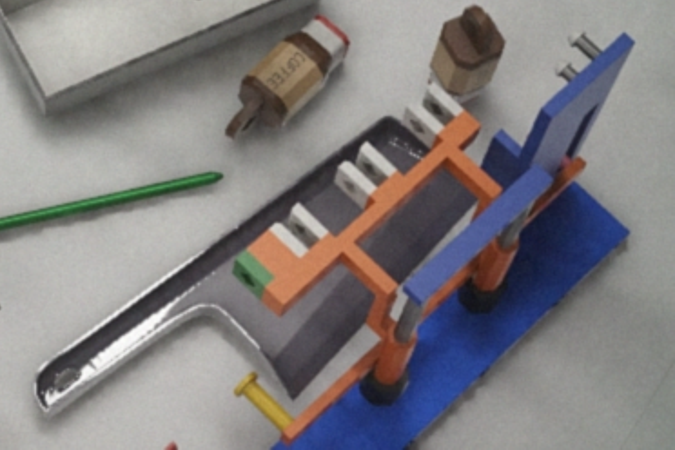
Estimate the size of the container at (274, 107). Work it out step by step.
Actual size ≈ 11.5 cm
Opposite edges: (227, 137), (337, 28)
Apparent size = √((337 − 227)² + (137 − 28)²) = 155 px
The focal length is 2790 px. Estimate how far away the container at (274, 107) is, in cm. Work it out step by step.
Distance from the camera = focal length × actual size ÷ apparent size = 2790 × 11.5 ÷ 155 = 207.0 cm
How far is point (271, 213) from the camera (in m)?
1.975
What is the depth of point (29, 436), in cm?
190.8
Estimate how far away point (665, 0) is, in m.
2.077
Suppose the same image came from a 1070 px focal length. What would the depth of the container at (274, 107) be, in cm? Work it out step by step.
Distance from the camera = focal length × actual size ÷ apparent size = 1070 × 11.5 ÷ 155 = 79.4 cm
